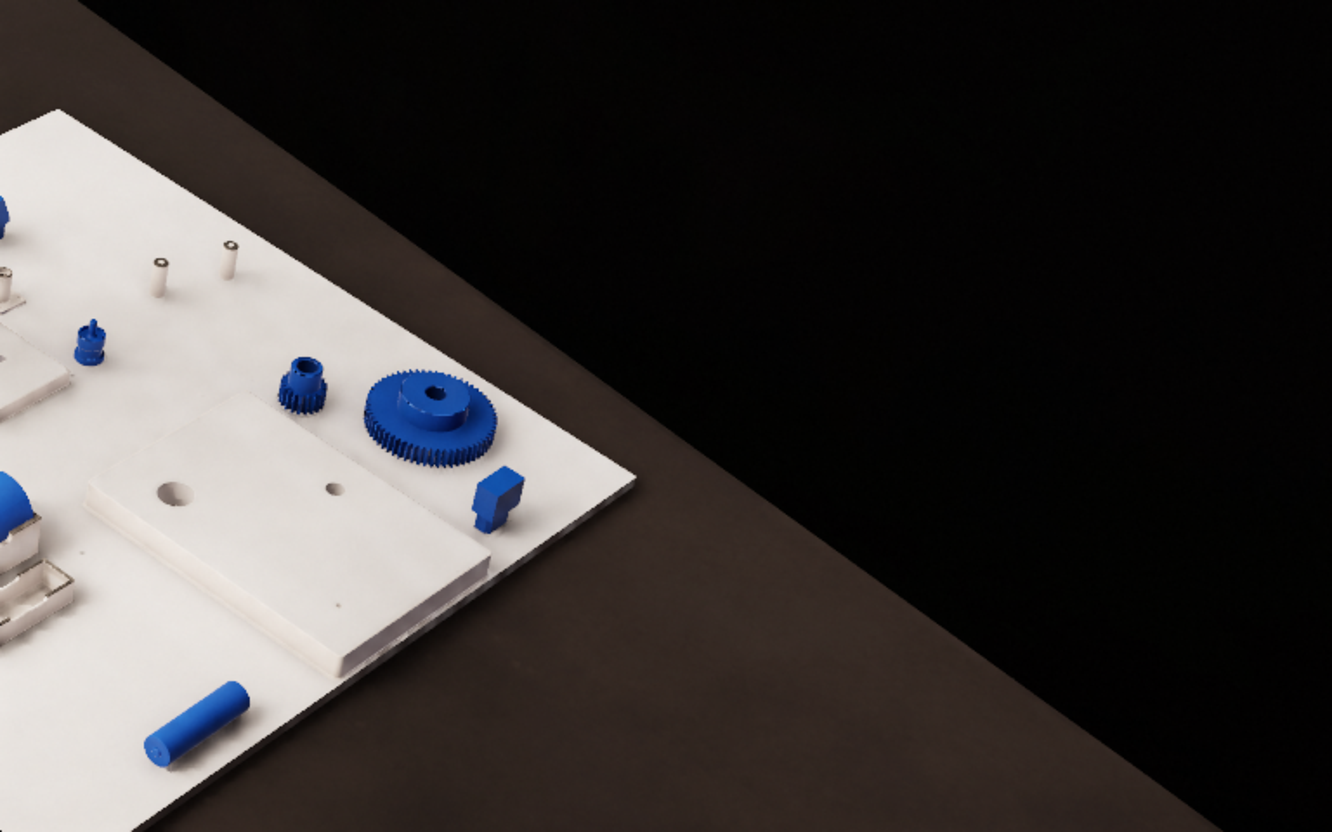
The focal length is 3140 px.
Question: Please work out how wide the large blue round gear near column 418, row 404 is.
1) 13 centimetres
2) 6 centimetres
3) 3 centimetres
4) 1 centimetre
Answer: 2)

Question: Between the blue block near column 493, row 513 and the slim blue bar near column 198, row 723, what's the distance?
1) 20 centimetres
2) 37 centimetres
Answer: 1)

Question: How far back from the lens is the slim blue bar?
1) 72 centimetres
2) 129 centimetres
Answer: 2)

